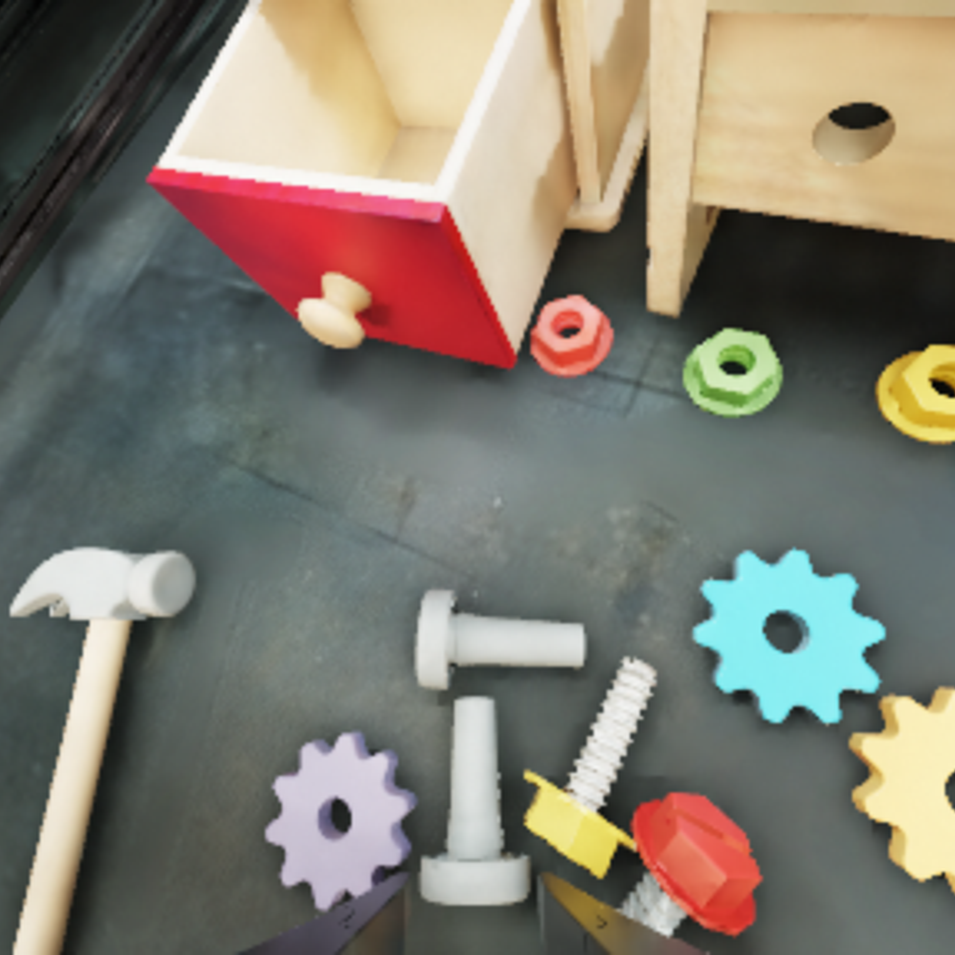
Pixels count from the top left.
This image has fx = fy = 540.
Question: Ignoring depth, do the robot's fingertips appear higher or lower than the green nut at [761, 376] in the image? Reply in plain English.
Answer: In the image, the robot's fingertips appear lower than the green nut at [761, 376].

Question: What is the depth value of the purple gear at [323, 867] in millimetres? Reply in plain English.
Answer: The estimated depth of the purple gear at [323, 867] from the camera is 185 millimetres.

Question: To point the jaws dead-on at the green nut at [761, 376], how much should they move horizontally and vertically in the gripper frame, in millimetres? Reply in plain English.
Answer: To line the gripper up with the green nut at [761, 376] in its own frame, it should move 102 millimetres to the right and 162 millimetres up.

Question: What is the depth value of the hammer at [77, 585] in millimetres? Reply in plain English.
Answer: The estimated depth of the hammer from the camera is 226 millimetres.

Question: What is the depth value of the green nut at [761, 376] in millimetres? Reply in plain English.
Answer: The estimated depth of the green nut at [761, 376] from the camera is 195 millimetres.

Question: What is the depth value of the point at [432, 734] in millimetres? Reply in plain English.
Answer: The estimated depth of the point at [432, 734] from the camera is 199 millimetres.

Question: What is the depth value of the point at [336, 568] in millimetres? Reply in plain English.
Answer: The estimated depth of the point at [336, 568] from the camera is 229 millimetres.

